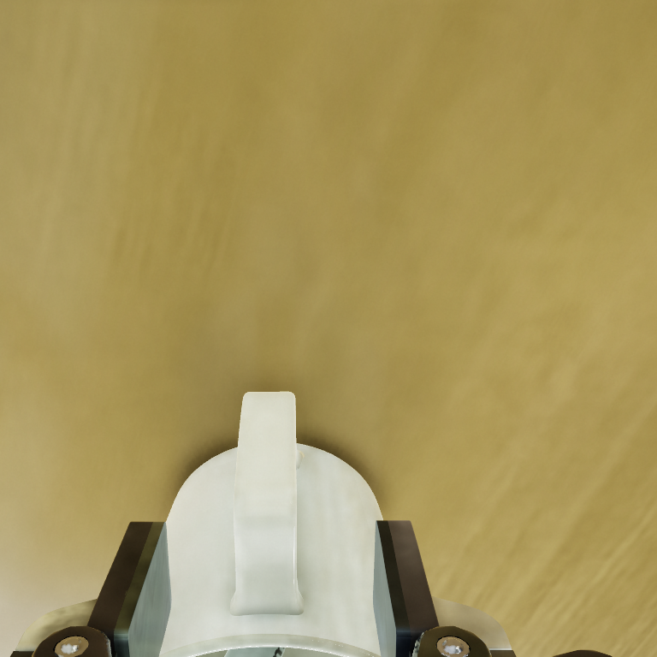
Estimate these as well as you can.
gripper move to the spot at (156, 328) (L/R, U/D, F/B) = Left 39 millimeters / up 30 millimeters / forward 81 millimeters
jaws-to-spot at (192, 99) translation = Left 23 millimeters / up 99 millimeters / forward 62 millimeters
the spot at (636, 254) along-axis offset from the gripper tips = 75 millimeters
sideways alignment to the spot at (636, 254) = Right 107 millimeters
